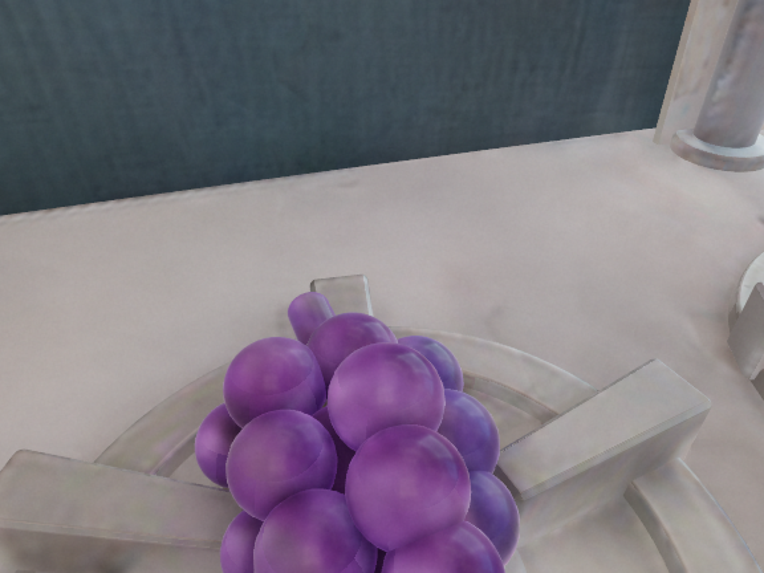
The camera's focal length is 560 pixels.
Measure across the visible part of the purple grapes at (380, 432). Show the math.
Real size ≈ 4.9 cm
Opposite edges: (197, 432), (498, 432)
Size in pixels = 498 − 197 = 301 px
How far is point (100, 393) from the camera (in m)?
0.139
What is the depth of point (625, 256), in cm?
18.3
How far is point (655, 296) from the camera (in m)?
0.167
